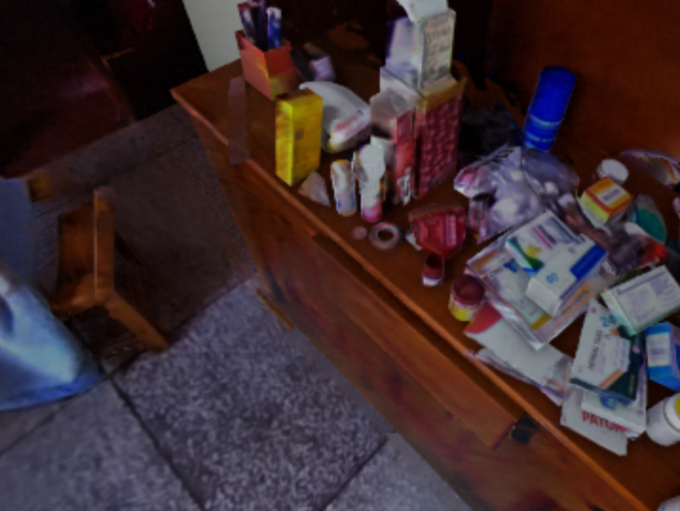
**Question:** Estimate the camera's range to the wooden furniture located at (464, 377). I need it in metres. Format: JSON
**Answer:** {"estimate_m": 0.600}

**Question:** Farther one, the crumpled plastic bag located at (508, 202) or the spot at (244, 113)? Format: JSON
**Answer:** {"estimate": "spot at (244, 113)"}

**Question:** what is distance of the spot at (375, 306) to the camera
I need it in metres. Format: JSON
**Answer:** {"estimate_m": 0.699}

